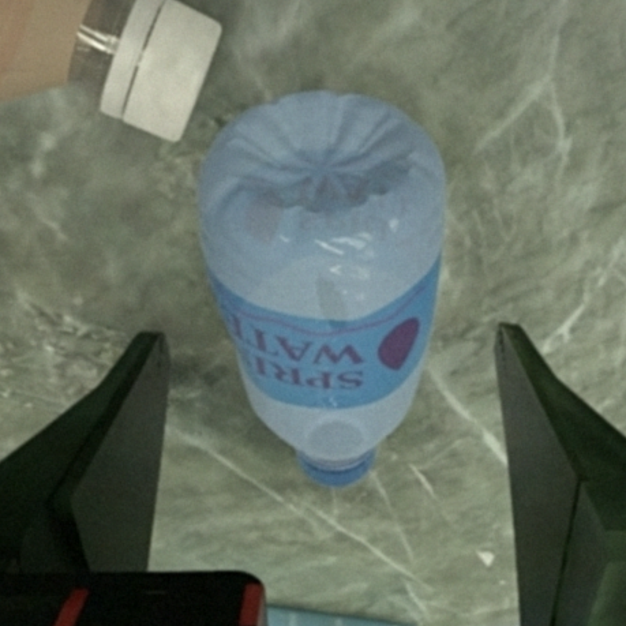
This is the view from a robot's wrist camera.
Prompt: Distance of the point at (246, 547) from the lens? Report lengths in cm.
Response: 38.3 centimetres

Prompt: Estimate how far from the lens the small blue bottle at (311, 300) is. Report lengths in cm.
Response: 16.2 centimetres

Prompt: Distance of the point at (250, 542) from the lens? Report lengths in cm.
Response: 37.9 centimetres

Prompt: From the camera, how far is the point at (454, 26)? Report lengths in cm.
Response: 18.7 centimetres

